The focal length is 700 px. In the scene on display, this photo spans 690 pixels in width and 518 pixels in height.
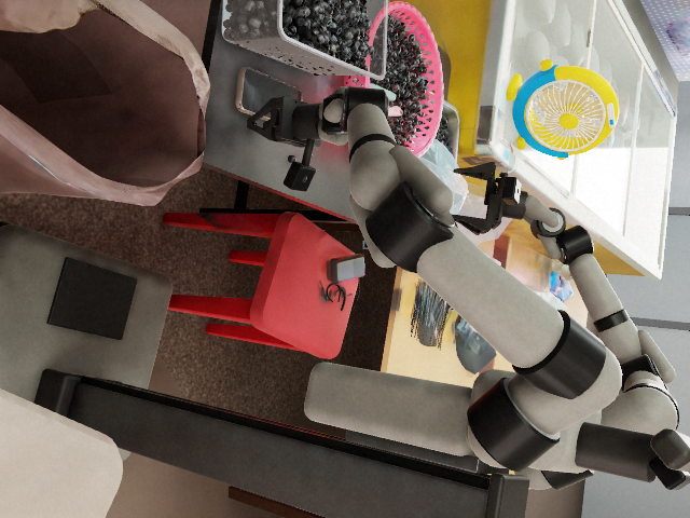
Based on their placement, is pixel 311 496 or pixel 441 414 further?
pixel 311 496

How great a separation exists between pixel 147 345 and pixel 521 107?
110.1 centimetres

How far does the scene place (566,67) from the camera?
1.66 m

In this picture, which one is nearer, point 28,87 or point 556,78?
point 28,87

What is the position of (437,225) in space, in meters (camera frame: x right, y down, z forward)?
(0.097, -0.036, 0.737)

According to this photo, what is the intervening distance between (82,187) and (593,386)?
2.185 feet

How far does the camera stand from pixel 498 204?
4.415 feet

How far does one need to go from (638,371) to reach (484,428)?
1.855 feet

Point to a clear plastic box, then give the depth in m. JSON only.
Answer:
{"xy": [262, 17], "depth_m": 1.056}

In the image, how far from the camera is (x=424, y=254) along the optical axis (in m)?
0.75

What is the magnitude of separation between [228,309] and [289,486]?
683 millimetres

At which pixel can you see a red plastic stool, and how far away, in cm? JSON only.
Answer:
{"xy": [304, 266], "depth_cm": 176.0}

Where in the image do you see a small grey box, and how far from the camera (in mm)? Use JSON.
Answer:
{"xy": [350, 263], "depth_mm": 1881}

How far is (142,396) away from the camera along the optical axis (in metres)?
1.36

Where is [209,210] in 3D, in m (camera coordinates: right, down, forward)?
(-0.400, -0.142, 2.081)

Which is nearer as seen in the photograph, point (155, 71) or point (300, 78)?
point (155, 71)

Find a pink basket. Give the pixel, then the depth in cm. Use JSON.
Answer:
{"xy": [439, 101], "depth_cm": 154.0}

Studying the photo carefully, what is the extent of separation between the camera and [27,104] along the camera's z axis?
1.35m

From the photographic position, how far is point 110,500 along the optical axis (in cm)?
89.3

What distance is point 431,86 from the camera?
154.2 cm

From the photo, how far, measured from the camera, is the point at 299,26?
1.14m
